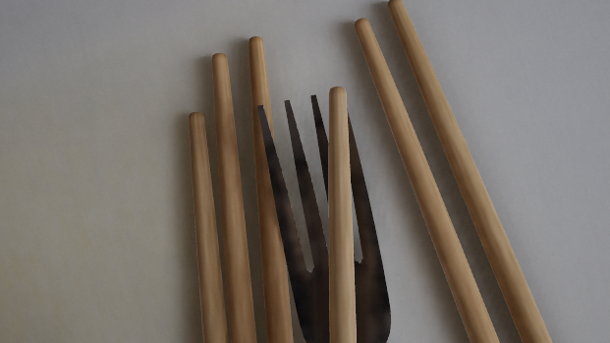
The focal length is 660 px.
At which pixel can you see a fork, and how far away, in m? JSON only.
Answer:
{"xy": [308, 288], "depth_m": 0.158}

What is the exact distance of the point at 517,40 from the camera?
0.154 metres

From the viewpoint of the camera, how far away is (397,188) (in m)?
0.158

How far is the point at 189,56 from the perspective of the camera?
0.158 m

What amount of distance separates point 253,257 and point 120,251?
0.108ft

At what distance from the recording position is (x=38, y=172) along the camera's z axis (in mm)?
162

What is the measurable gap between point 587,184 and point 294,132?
72 mm

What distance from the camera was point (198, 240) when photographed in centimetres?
15.6

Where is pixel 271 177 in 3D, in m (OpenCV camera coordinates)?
(-0.008, 0.001, 0.150)

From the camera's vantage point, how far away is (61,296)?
0.164 metres

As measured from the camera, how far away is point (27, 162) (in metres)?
0.162

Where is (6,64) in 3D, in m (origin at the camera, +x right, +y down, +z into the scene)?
(-0.071, -0.026, 0.160)

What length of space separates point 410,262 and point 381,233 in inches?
0.40

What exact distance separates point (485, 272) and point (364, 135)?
45mm

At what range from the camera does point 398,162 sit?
0.158 metres
